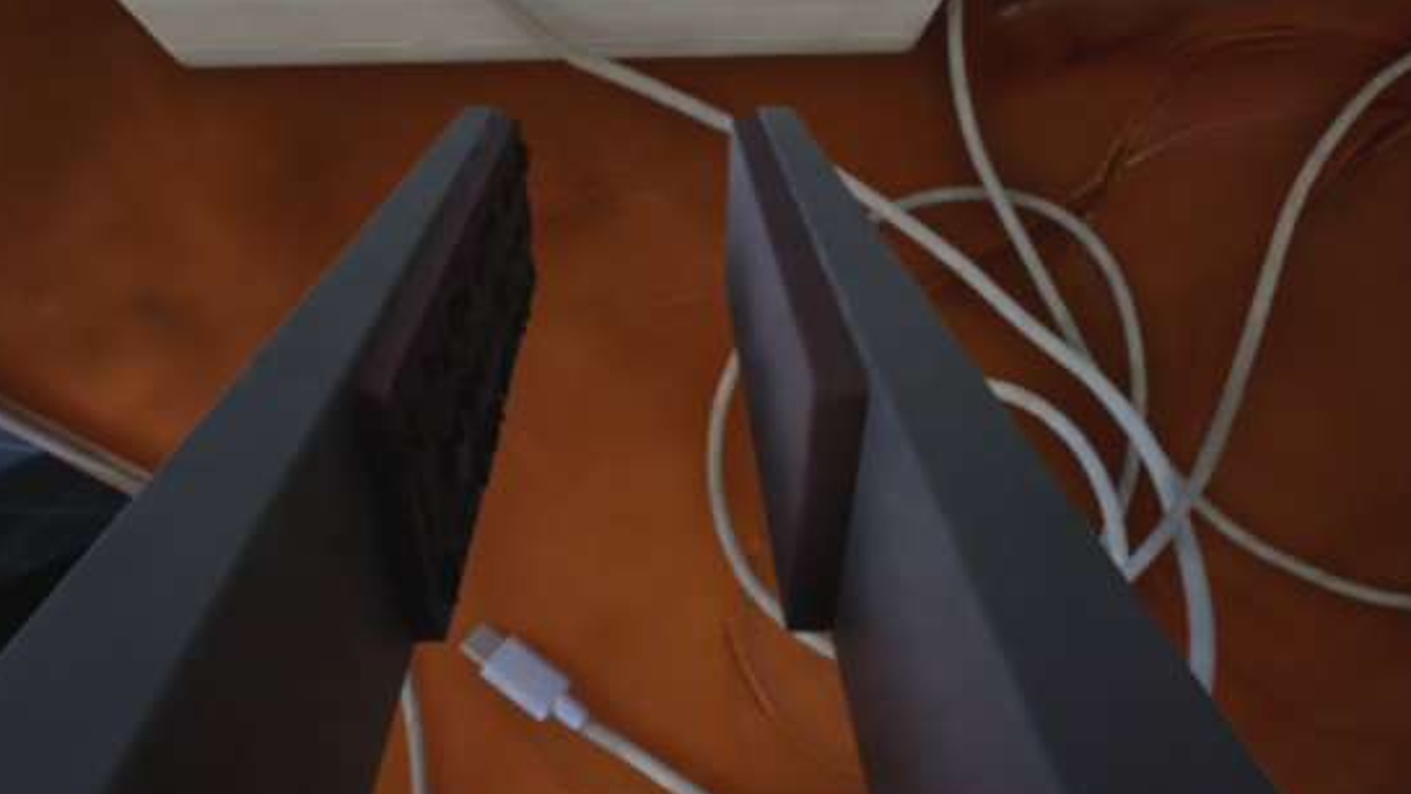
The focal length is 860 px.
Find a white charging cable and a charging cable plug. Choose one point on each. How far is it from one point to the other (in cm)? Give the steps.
White charging cable: pixel (1246, 359), depth ≈ 18.8 cm
Charging cable plug: pixel (540, 683), depth ≈ 18.9 cm
Gap in the image plane ≈ 16.9 cm
Depth gap = 18.9 − 18.8 = 0.1 cm
Distance = √(gap in the image plane² + depth gap²) = √(16.9² + 0.1²) = 16.9 cm
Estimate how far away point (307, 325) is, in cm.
4.8
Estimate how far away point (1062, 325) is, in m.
0.21
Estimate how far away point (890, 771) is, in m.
0.04
